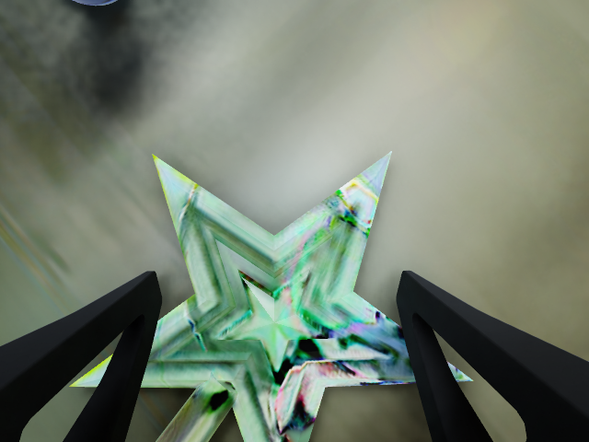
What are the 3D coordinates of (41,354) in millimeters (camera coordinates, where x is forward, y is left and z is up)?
(63, 48, -25)

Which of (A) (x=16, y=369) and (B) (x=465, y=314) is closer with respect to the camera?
(A) (x=16, y=369)

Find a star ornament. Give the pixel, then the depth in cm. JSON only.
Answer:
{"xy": [280, 296], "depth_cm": 11.8}

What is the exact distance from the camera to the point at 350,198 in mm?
123

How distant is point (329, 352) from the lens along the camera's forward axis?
0.121m

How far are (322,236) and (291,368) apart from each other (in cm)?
4.9

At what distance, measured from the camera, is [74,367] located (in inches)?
2.82

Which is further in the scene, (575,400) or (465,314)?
(465,314)

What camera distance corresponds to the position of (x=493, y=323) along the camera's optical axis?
0.253ft

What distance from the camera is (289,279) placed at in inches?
4.84

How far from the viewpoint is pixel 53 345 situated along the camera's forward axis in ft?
0.218

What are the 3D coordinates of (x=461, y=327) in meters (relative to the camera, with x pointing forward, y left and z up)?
(0.080, -0.040, -0.026)

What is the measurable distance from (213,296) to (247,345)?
2.2 centimetres

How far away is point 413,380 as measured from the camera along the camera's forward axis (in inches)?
4.78

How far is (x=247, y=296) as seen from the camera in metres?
0.119

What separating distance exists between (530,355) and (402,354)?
0.203 feet

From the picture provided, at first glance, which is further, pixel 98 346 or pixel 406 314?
pixel 406 314

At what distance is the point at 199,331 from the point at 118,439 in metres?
0.038
